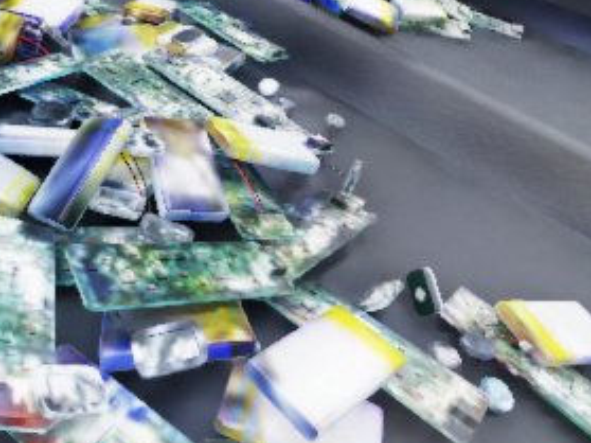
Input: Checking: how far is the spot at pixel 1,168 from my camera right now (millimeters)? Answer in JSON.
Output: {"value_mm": 103}
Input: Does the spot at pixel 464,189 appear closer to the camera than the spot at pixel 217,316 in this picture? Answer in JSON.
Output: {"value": false}
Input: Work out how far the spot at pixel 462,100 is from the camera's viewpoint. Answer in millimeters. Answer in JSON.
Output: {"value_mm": 196}
